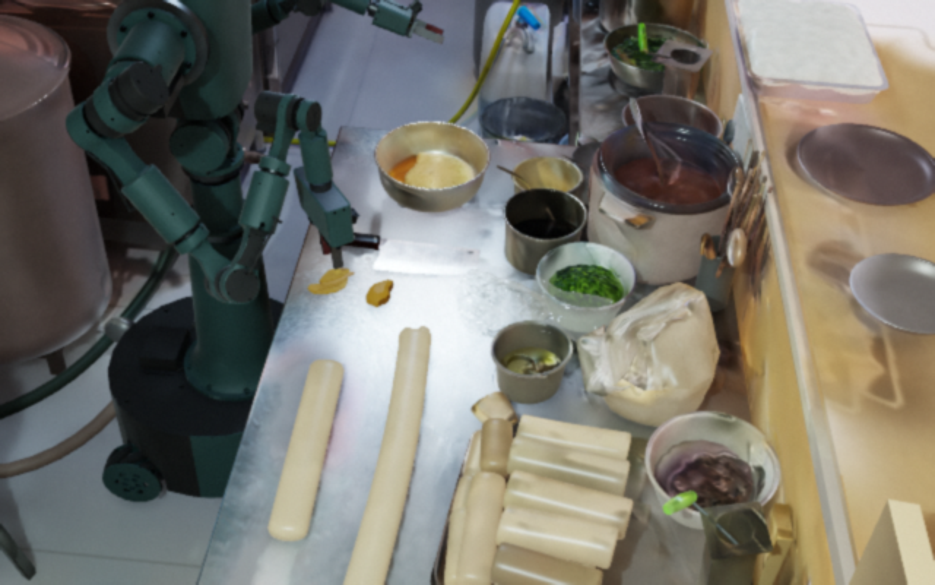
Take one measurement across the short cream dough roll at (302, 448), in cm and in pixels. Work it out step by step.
True size ≈ 5.6 cm
Edges: (289, 445), (325, 454)
Size in pixels = √((325 − 289)² + (454 − 445)²) = 37 px
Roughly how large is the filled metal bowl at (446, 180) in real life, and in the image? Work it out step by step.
True size ≈ 21.2 cm
Edges: (378, 166), (487, 166)
Size in pixels = 487 − 378 = 109 px
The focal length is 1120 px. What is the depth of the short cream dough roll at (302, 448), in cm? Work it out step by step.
Distance = focal length × true size ÷ size in pixels = 1120 × 5.6 ÷ 37 = 169.5 cm
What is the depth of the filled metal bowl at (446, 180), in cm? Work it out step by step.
Distance = focal length × true size ÷ size in pixels = 1120 × 21.2 ÷ 109 = 217.8 cm
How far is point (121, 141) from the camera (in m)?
1.751
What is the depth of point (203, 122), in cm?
210.3
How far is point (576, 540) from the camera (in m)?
1.450
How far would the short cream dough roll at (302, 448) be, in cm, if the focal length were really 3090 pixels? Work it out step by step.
Distance = focal length × true size ÷ size in pixels = 3090 × 5.6 ÷ 37 = 467.7 cm
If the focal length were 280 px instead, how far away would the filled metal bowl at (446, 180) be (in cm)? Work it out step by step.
Distance = focal length × true size ÷ size in pixels = 280 × 21.2 ÷ 109 = 54.5 cm
